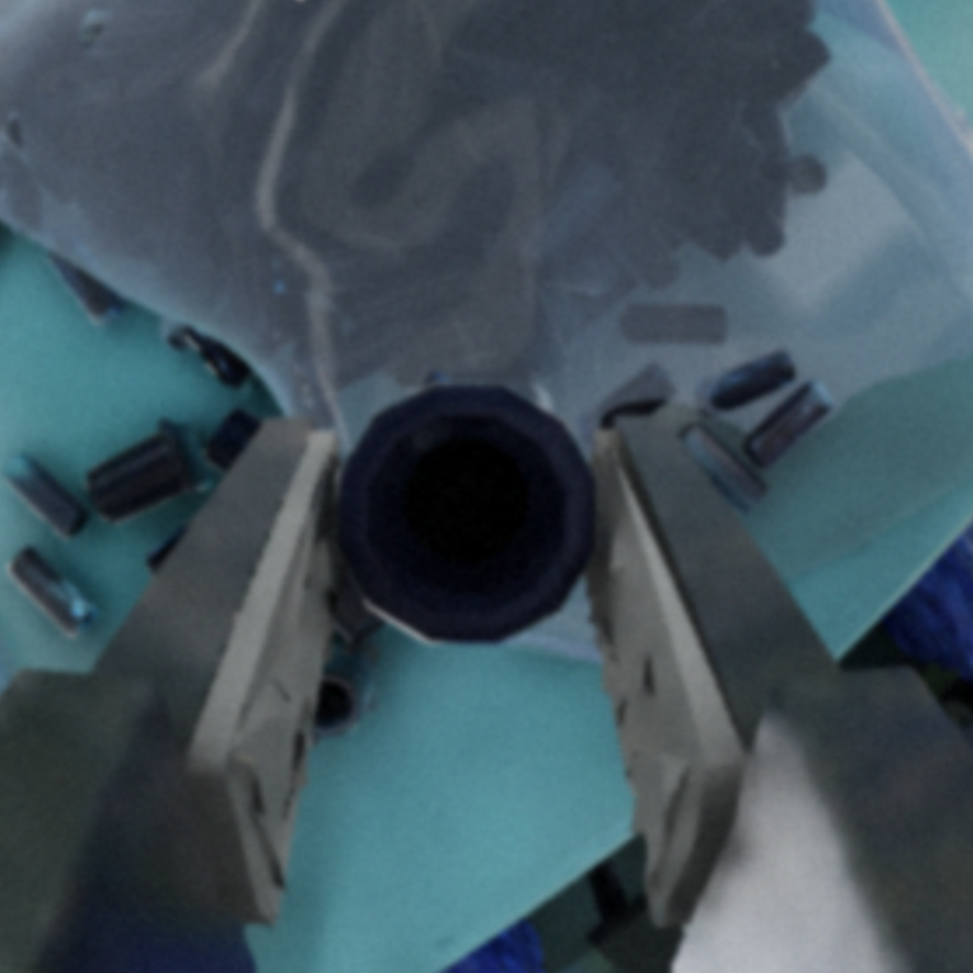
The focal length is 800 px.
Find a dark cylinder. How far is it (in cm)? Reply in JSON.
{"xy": [768, 449], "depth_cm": 22.6}
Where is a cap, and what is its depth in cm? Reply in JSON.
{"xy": [509, 516], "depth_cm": 8.7}
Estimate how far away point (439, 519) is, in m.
0.087
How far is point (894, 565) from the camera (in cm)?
23.8
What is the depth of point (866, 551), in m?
0.239
